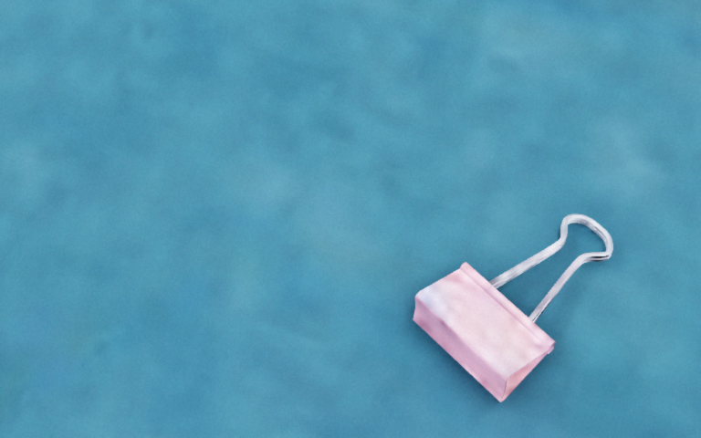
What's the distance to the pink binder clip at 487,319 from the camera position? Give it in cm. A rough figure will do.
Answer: 31
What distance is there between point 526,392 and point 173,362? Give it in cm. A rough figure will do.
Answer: 9
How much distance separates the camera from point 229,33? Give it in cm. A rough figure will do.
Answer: 36
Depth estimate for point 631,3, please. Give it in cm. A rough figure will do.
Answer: 36
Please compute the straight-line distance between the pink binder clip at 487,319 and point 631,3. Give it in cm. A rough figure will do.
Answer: 12
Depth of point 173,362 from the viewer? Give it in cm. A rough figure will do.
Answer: 32
